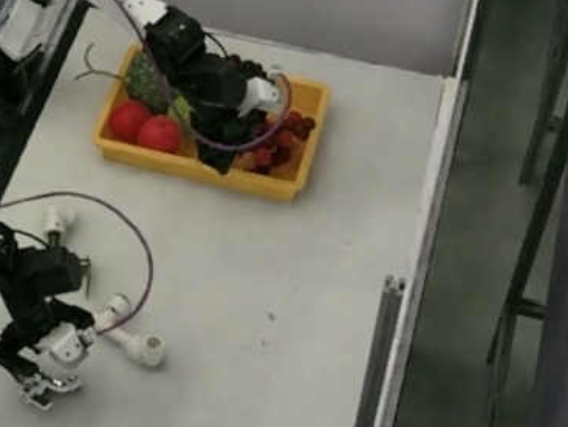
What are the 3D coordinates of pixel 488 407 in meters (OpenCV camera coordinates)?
(0.422, 0.402, 3.210)

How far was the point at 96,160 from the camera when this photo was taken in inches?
104.77

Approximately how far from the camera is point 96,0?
2.354m

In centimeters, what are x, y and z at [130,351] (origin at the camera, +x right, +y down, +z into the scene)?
(-24.0, 21.7, 239.6)

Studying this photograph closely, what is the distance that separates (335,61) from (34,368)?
94.0 cm

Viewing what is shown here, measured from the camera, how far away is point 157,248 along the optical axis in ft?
8.380

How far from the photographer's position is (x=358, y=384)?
7.941 feet

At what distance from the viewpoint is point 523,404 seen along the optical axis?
3508 millimetres

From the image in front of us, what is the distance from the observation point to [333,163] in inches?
106.01

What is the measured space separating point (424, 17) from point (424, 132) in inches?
8.62

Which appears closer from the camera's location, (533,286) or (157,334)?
(157,334)

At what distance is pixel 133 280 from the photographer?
251.1 centimetres

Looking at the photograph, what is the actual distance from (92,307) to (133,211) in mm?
207

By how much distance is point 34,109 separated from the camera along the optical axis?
2.739 metres

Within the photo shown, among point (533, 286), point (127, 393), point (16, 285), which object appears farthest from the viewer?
point (533, 286)

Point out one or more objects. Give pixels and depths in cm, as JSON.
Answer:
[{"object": "white pipe fitting", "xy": [144, 350], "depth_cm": 237.7}, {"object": "red round fruit", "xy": [150, 138], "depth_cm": 259.7}]

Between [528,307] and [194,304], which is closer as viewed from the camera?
[194,304]

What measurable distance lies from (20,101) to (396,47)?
2.330 feet
